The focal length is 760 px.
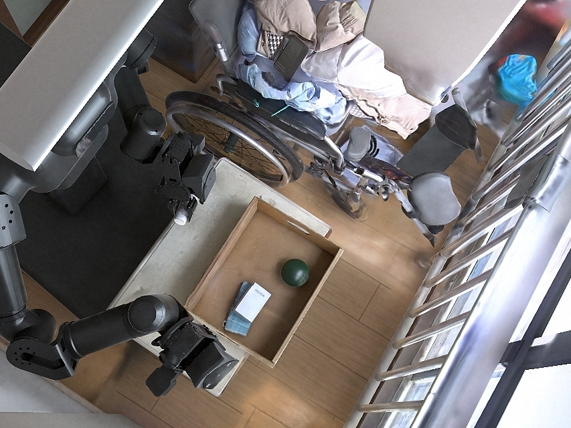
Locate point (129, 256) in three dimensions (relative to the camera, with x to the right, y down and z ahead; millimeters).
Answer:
(-461, 126, 2242)

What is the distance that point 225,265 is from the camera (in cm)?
204.2

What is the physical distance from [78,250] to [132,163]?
0.310 m

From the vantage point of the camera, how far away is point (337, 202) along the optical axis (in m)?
2.577

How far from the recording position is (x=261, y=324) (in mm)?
2007

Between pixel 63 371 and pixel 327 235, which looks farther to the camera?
pixel 327 235

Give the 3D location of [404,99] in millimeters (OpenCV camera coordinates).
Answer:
(337, -323, 2164)

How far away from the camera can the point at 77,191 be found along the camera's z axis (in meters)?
2.153

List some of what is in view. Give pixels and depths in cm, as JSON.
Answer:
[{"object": "beige puffy jacket", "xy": [350, 15], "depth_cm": 186.5}, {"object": "blue jacket", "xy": [316, 97], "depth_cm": 197.9}, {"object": "wheelchair", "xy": [428, 210], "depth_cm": 232.9}, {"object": "phone", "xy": [294, 58], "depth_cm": 197.1}, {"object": "small white carton", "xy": [260, 297], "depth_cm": 198.3}]

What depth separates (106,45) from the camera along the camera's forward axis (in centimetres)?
26.8

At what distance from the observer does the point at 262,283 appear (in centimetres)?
203.5

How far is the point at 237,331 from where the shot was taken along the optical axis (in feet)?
6.512

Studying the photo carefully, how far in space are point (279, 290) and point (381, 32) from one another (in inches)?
32.79

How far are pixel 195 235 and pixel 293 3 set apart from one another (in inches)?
26.09

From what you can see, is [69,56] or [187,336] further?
[187,336]

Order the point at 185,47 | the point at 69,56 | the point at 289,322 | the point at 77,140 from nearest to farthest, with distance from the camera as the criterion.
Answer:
the point at 69,56 → the point at 77,140 → the point at 289,322 → the point at 185,47

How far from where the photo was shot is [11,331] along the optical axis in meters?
1.532

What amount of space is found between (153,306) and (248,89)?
29.33 inches
